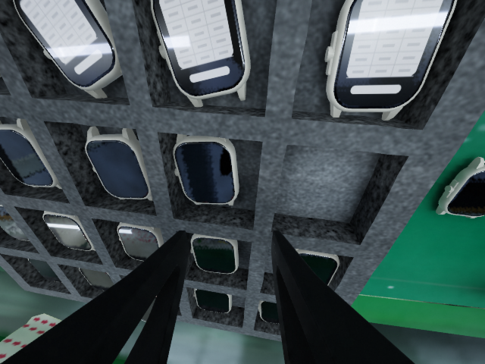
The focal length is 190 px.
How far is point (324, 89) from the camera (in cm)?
9.6
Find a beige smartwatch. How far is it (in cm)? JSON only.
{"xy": [203, 185], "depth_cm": 12.3}
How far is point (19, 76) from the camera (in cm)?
9.5
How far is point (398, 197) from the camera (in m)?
0.10
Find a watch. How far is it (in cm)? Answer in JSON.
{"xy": [200, 48], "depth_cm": 8.4}
